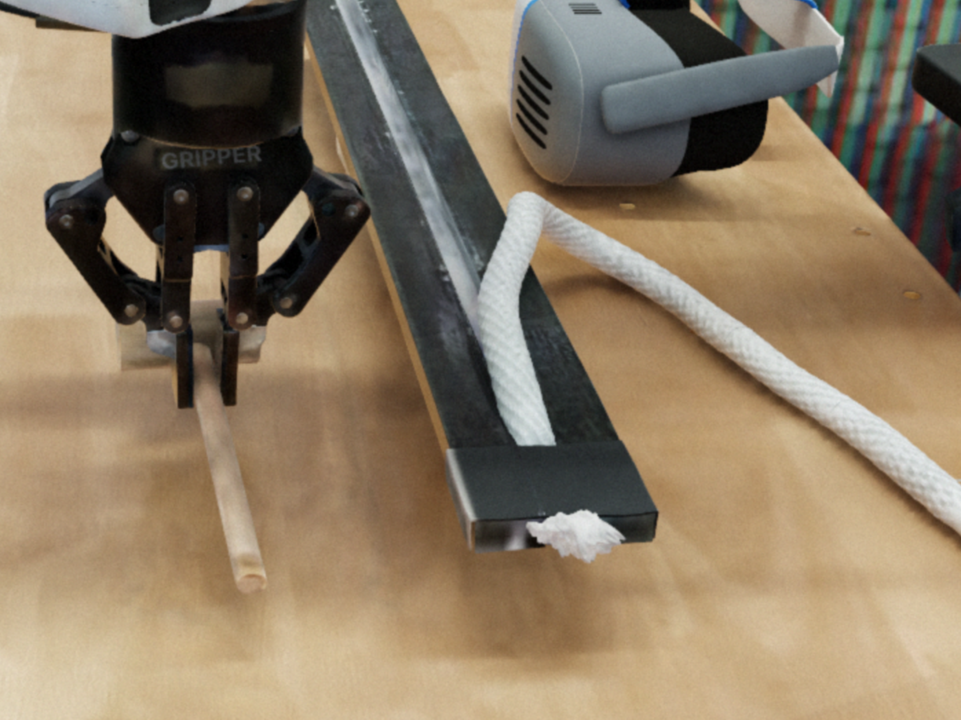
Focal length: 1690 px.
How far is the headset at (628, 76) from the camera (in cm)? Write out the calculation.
Actual size ≈ 19.5 cm
Endpoints: (508, 96), (843, 42)
Size in pixels = √((843 − 508)² + (96 − 42)²) = 339 px
Depth = focal length × actual size ÷ size in pixels = 1690 × 19.5 ÷ 339 = 97.2 cm
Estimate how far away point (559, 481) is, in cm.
63.1
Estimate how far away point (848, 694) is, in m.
0.615
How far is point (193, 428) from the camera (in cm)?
76.8
